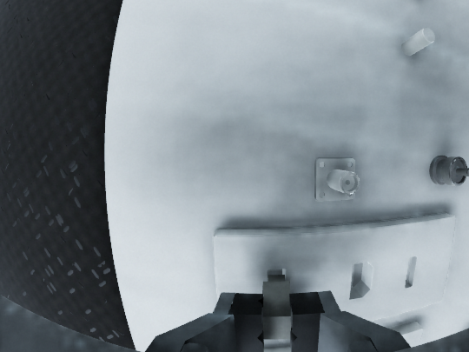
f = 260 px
1. How far ahead along the tool axis is the dark grey stepped cylinder at (x=453, y=176) from the TCP, in cm?
1.4
2. You're looking through the wrist camera. How would you move to aim straight at the dark grey stepped cylinder at (x=453, y=176), in cm? Count right and up as positive.
[8.2, 4.7]
